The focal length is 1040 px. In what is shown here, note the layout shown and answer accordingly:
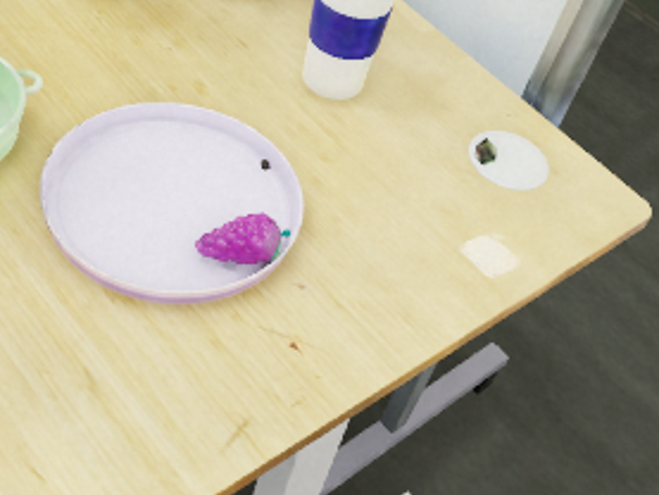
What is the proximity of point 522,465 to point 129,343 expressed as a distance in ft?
3.816

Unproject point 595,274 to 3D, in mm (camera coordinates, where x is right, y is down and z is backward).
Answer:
(573, 57, -2238)

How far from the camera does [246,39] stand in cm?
118.7

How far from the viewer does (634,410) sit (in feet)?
6.614

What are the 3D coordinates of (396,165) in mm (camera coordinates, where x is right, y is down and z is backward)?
(71, -88, -1097)

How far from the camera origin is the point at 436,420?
190.6cm

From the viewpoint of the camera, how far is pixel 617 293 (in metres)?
2.214

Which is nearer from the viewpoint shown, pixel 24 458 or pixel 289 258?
pixel 24 458

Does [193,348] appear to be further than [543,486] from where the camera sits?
No

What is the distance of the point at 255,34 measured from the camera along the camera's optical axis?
3.927 feet

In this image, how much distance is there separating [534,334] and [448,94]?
996mm

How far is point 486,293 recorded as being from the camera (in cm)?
100.3

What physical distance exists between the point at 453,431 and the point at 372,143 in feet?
3.009

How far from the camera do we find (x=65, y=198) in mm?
968

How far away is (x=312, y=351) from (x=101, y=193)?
0.834 feet

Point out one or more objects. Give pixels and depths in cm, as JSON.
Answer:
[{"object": "purple toy grapes", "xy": [222, 246], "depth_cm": 93.6}, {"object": "lavender round plate", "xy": [146, 189], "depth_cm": 99.6}]

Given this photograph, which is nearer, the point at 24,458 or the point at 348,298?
the point at 24,458

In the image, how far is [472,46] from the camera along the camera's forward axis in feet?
4.345
